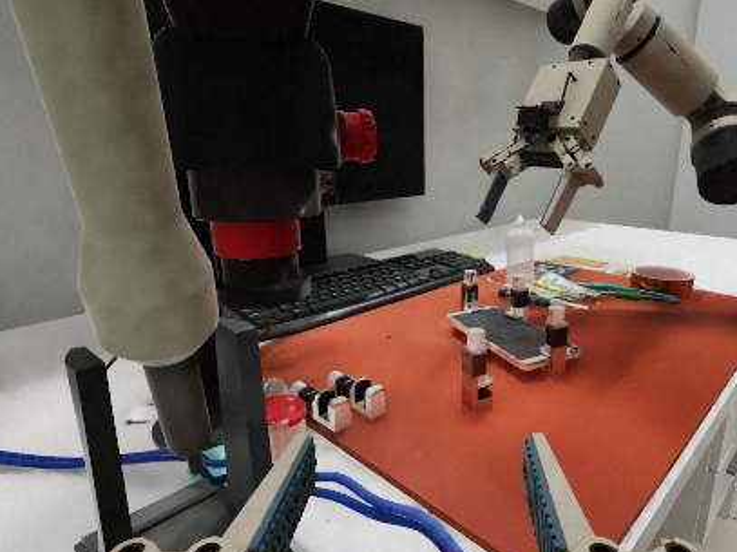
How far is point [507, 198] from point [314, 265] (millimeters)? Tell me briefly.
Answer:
Point [314, 265] lies at a distance from point [507, 198] of about 672 millimeters.
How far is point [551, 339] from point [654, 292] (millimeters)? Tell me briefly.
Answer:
Point [654, 292] lies at a distance from point [551, 339] of about 318 millimeters.
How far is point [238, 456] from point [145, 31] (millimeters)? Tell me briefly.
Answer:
Point [145, 31] lies at a distance from point [238, 456] of about 196 millimeters.
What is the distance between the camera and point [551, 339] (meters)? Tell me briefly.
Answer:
In this image, the depth of point [551, 339] is roughly 0.428 meters.
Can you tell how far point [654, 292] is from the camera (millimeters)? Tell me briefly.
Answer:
Along the camera's viewing axis, point [654, 292] is 631 millimeters out.
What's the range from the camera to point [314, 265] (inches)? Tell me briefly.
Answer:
In camera coordinates, point [314, 265] has a depth of 35.0 inches.
